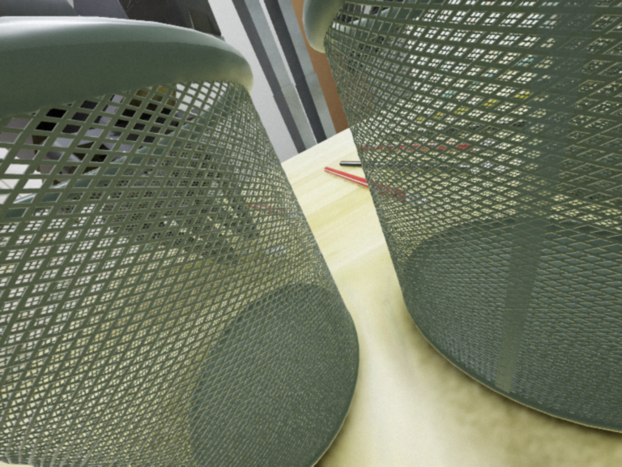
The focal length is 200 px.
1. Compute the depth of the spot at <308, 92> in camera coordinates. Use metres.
0.664 m
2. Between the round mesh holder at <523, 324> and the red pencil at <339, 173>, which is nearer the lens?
the round mesh holder
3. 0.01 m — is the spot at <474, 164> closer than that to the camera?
no
